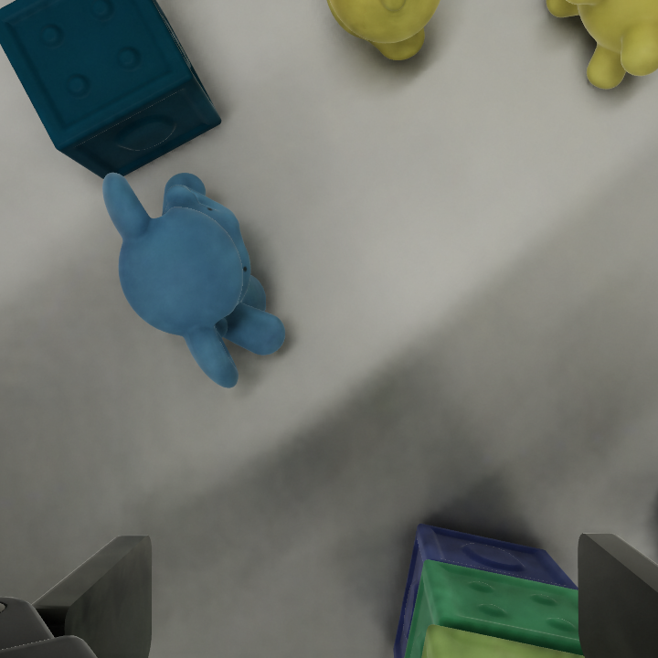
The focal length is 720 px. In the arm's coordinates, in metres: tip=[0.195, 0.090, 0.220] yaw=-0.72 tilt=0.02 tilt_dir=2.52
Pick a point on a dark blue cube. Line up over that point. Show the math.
Dark blue cube: at (100, 115)
Spot straight below the gripper: (365, 448)
Error right in the picture: about -0.092 m
Error up in the picture: about 0.123 m
Picture right, in the arm's axes = (cos(yaw), sin(yaw)) = (cos(-0.72), sin(-0.72)) = (0.752, -0.659)
Picture up, in the arm's axes = (-sin(yaw), cos(yaw)) = (0.659, 0.752)
Move = error right * picture right + error up * picture up = -0.092 * (0.752, -0.659) + 0.123 * (0.659, 0.752) = (0.012, 0.153) m
Target = tip + move = (0.195, 0.090) + (0.012, 0.153) = (0.207, 0.243) m
Distance to move = sqrt(0.012^2 + 0.153^2) = 0.153 m
Lined up already (within 0.02 m)? 0.153 >= 0.02, so no
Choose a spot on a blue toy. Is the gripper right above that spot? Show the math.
Blue toy: at (173, 271)
Spot straight below the gripper: (365, 448)
Error right in the picture: about -0.057 m
Error up in the picture: about 0.065 m
Picture right, in the arm's axes = (cos(yaw), sin(yaw)) = (cos(-0.72), sin(-0.72)) = (0.752, -0.659)
Picture up, in the arm's axes = (-sin(yaw), cos(yaw)) = (0.659, 0.752)
Move = error right * picture right + error up * picture up = -0.057 * (0.752, -0.659) + 0.065 * (0.659, 0.752) = (0.000, 0.086) m
Target = tip + move = (0.195, 0.090) + (0.000, 0.086) = (0.195, 0.176) m
Distance to move = sqrt(0.000^2 + 0.086^2) = 0.086 m
Lined up (within 0.02 m)? 0.086 >= 0.02, so no
